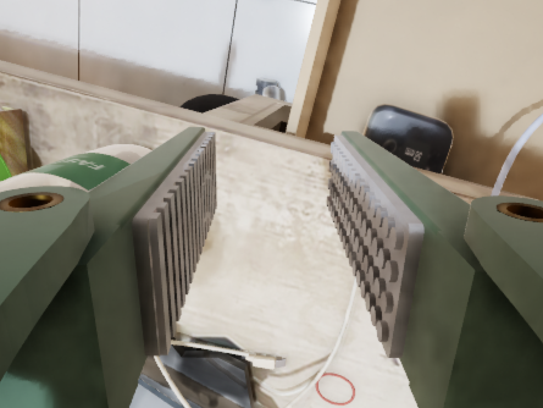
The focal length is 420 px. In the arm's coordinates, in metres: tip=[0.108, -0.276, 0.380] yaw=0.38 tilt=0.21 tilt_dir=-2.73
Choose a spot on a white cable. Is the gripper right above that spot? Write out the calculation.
White cable: at (344, 324)
Going straight down, the gripper lands at: (338, 88)
Error right in the picture: about 0.026 m
Error up in the picture: about -0.150 m
Picture right, in the arm's axes = (cos(yaw), sin(yaw)) = (cos(0.38), sin(0.38)) = (0.929, 0.371)
Picture up, in the arm's axes = (-sin(yaw), cos(yaw)) = (-0.371, 0.929)
Move = error right * picture right + error up * picture up = 0.026 * (0.929, 0.371) + (-0.150) * (-0.371, 0.929) = (0.080, -0.130) m
Goal = tip + move = (0.108, -0.276) + (0.080, -0.130) = (0.188, -0.406) m
Distance to move = sqrt(0.080^2 + (-0.130)^2) = 0.153 m
Lined up (within 0.02 m)? 0.153 >= 0.02, so no
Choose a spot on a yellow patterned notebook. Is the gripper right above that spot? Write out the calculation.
Yellow patterned notebook: at (1, 120)
Going straight down, the gripper lands at: (338, 88)
Error right in the picture: about -0.211 m
Error up in the picture: about -0.016 m
Picture right, in the arm's axes = (cos(yaw), sin(yaw)) = (cos(0.38), sin(0.38)) = (0.929, 0.371)
Picture up, in the arm's axes = (-sin(yaw), cos(yaw)) = (-0.371, 0.929)
Move = error right * picture right + error up * picture up = -0.211 * (0.929, 0.371) + (-0.016) * (-0.371, 0.929) = (-0.190, -0.093) m
Goal = tip + move = (0.108, -0.276) + (-0.190, -0.093) = (-0.082, -0.369) m
Distance to move = sqrt((-0.190)^2 + (-0.093)^2) = 0.212 m
Lined up (within 0.02 m)? 0.212 >= 0.02, so no
